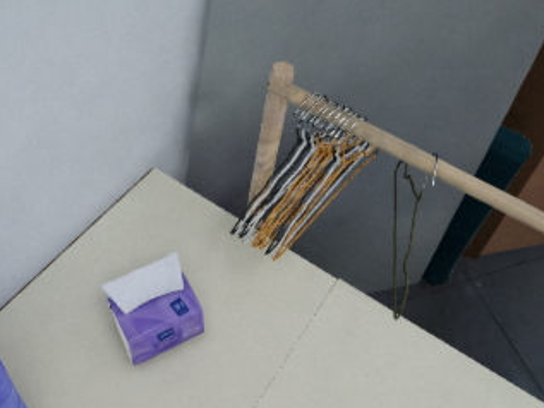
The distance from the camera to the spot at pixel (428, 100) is 1.4 metres.
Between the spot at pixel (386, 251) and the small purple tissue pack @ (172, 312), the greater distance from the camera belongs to the spot at pixel (386, 251).
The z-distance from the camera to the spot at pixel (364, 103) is 1.3 metres.
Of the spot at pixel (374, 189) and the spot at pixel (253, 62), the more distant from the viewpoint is the spot at pixel (374, 189).
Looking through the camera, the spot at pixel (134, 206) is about 1.1 metres away.
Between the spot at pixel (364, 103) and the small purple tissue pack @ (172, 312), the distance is 0.6 metres.
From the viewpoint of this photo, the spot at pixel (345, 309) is 1.1 metres away.
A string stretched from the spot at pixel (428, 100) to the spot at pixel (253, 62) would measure 0.4 metres.
